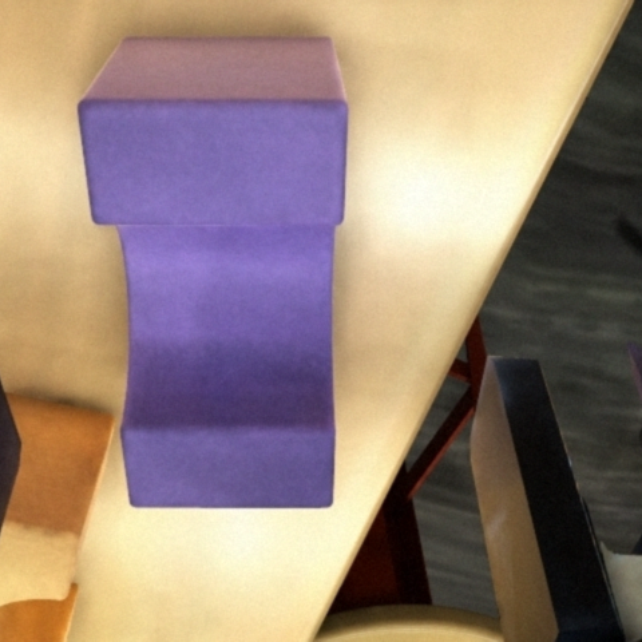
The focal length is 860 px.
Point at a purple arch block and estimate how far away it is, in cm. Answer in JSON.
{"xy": [252, 121], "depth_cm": 11.8}
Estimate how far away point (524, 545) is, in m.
0.09
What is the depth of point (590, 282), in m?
1.36
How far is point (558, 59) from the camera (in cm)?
15.2
